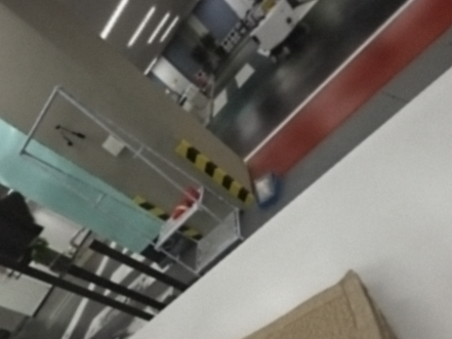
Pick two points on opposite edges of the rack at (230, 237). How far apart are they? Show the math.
True size ≈ 58.0 cm
Opposite edges: (113, 218), (157, 153)
Apparent size = √((157 − 113)² + (218 − 153)²) = 78 px
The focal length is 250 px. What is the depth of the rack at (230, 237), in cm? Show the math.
Depth = focal length × true size / apparent size = 250 × 58.0 / 78 = 185.9 cm
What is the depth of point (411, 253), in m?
0.27
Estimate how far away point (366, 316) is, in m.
0.22
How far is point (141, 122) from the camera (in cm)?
183.0
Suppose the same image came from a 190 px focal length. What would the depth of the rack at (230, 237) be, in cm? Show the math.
Depth = focal length × true size / apparent size = 190 × 58.0 / 78 = 141.3 cm
